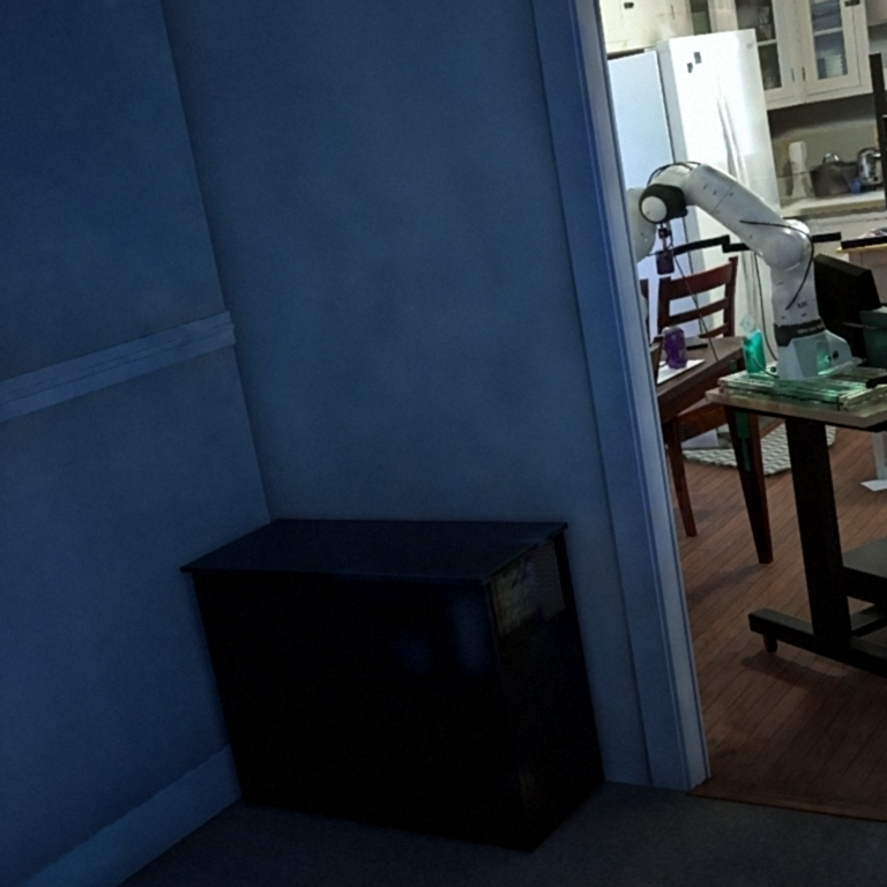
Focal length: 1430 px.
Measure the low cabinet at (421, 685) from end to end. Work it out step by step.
Physical span ~ 94.9 cm
Edge pixels: (216, 683), (590, 687)
Span in pixels = sqrt((590 - 216)**2 + (687 - 683)**2) = 374 px
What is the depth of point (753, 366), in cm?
383.4
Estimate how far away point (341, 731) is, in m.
3.428
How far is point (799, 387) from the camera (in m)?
3.590
